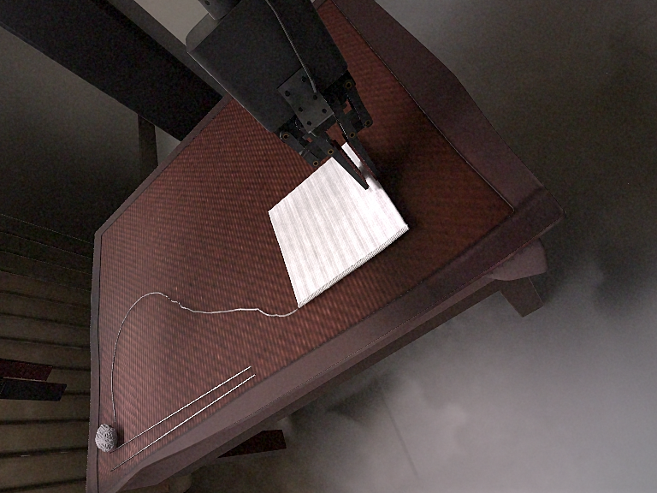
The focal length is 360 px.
Question: The spot at pixel (254, 59) is how far from the camera? Use a full sentence.
Answer: The spot at pixel (254, 59) lies at roughly 28.2 cm from the camera.

Question: Camera distance of the spot at pixel (7, 289)? Use a full sentence.
Answer: From where the picture was taken, the spot at pixel (7, 289) is about 81.4 cm away.

Question: distance from camera to the small white yarn ball at pixel (106, 438)? Use a full sentence.
Answer: The camera is separated from the small white yarn ball at pixel (106, 438) by 55.7 cm.

Question: Depth reading at the spot at pixel (204, 42)? Use a full sentence.
Answer: The estimated depth of the spot at pixel (204, 42) from the camera is 26.3 cm.

Question: So is the spot at pixel (30, 283) further from the camera than 200 cm, would you say?
Answer: no

Question: How far is the spot at pixel (219, 162) from where the picture was taken? Use a full sentence.
Answer: The spot at pixel (219, 162) is at a depth of 68.6 cm.

Question: Pick the nearer of the spot at pixel (109, 256) and the spot at pixel (505, 171). Use a full sentence.
Answer: From the camera's viewpoint, the closer of the spot at pixel (109, 256) and the spot at pixel (505, 171) is the spot at pixel (505, 171).

Question: If you measured straight from the spot at pixel (254, 59) to the small white yarn ball at pixel (106, 438) with a ruler, what would you get? Use a full sentence.
Answer: The segment joining the spot at pixel (254, 59) and the small white yarn ball at pixel (106, 438) has a length of 59.6 cm.

